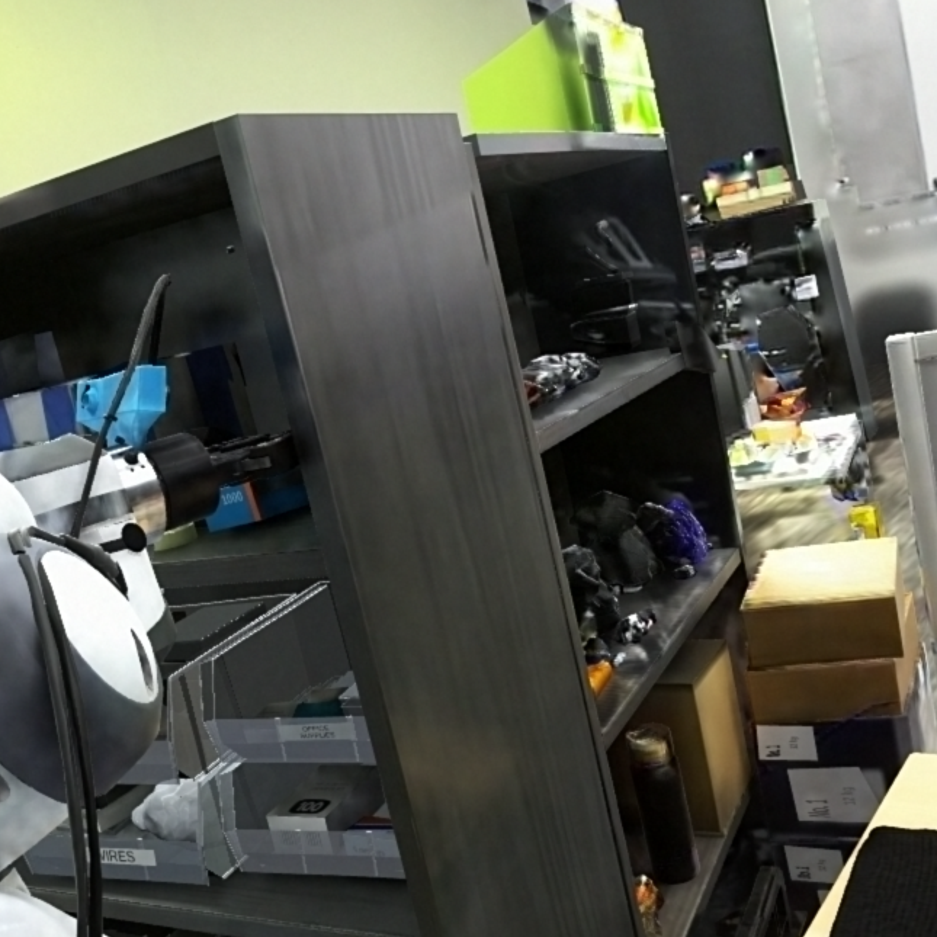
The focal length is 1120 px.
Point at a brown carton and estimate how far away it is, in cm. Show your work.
Pixel: (815, 589)
Edge pixels: (740, 608), (904, 596)
Span in pixels = sqrt((904 - 740)^2 + (608 - 596)^2) = 164 px
True span ≈ 27.8 cm
Depth = focal length * true span / span in pixels = 1120 * 27.8 / 164 = 189.9 cm
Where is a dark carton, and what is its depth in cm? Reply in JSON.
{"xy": [841, 785], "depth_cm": 180.0}
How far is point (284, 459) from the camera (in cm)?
93.8
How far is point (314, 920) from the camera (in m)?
1.118
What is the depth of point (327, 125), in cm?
98.8
